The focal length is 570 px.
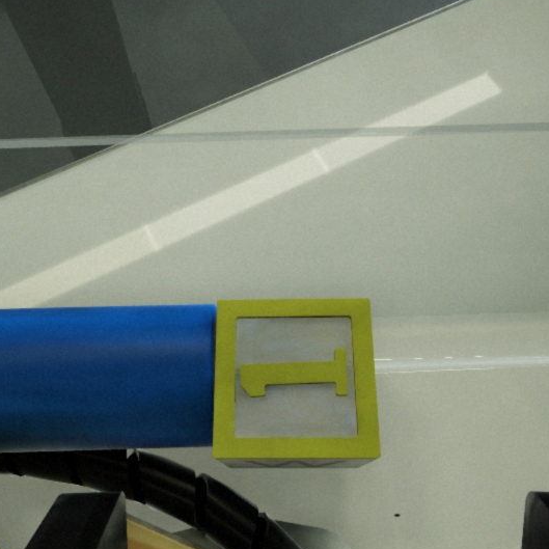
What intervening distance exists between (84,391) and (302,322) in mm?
42

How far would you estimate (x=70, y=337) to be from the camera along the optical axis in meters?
0.10

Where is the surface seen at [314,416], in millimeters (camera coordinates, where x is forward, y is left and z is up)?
(100, -7, -25)

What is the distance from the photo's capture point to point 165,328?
10.6 cm

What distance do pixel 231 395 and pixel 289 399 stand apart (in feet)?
0.03

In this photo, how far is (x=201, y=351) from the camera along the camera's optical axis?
10.3 centimetres

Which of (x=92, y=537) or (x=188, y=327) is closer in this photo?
(x=92, y=537)

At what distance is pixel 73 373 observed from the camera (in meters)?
0.10

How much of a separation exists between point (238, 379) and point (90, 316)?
0.03m

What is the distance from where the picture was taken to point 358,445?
0.318 feet

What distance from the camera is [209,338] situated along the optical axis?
10.5cm

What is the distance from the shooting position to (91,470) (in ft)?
0.37

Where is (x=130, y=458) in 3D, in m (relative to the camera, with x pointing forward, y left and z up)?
(0.122, 0.031, -0.040)

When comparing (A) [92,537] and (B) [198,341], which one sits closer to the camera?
(A) [92,537]

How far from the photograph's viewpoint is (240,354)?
0.10m
